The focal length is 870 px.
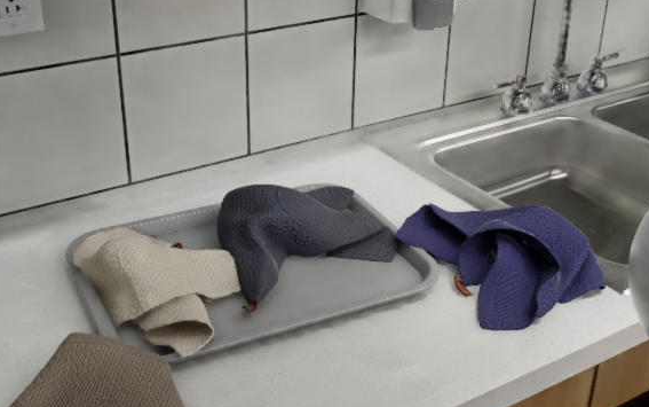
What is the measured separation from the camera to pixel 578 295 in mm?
1045

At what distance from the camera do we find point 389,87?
1497 millimetres

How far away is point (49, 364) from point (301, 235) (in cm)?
36.1

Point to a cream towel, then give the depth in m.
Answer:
(110, 257), 0.983 m

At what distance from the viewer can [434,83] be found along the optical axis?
5.087ft

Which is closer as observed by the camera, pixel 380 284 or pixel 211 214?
pixel 380 284

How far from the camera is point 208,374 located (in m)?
0.912

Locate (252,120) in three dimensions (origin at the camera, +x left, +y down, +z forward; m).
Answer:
(0.114, -0.130, 1.365)

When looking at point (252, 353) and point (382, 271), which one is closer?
point (252, 353)

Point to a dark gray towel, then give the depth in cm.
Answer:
(252, 212), 110.6 cm

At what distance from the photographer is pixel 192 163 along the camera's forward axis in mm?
1336

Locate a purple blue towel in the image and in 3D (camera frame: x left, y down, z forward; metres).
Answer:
(511, 302), at (-0.221, 0.116, 1.034)

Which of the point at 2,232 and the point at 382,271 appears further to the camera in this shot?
the point at 2,232

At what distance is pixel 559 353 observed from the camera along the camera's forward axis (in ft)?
3.136

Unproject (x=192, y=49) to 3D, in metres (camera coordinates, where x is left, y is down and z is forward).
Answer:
(0.192, -0.224, 1.256)

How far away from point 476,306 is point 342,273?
169 millimetres

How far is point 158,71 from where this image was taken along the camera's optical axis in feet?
4.068

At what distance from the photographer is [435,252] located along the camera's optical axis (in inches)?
43.79

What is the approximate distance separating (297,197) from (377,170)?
265mm

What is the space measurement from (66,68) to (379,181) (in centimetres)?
48.4
